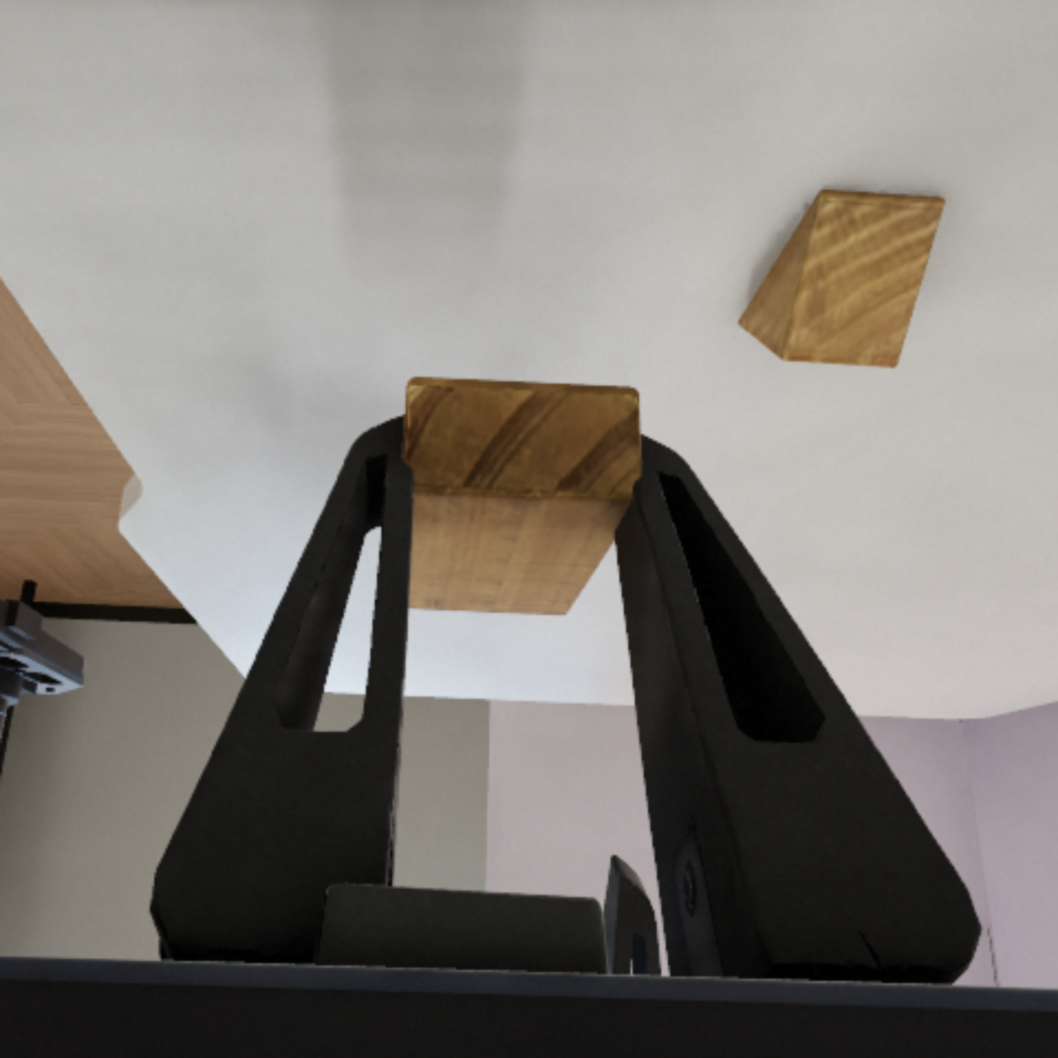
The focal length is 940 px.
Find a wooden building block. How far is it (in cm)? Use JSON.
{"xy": [854, 289], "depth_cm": 18.8}
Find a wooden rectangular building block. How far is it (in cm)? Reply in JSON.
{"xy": [512, 508], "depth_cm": 11.7}
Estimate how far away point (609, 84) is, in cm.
15.9
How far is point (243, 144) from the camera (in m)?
0.18
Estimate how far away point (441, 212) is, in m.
0.19
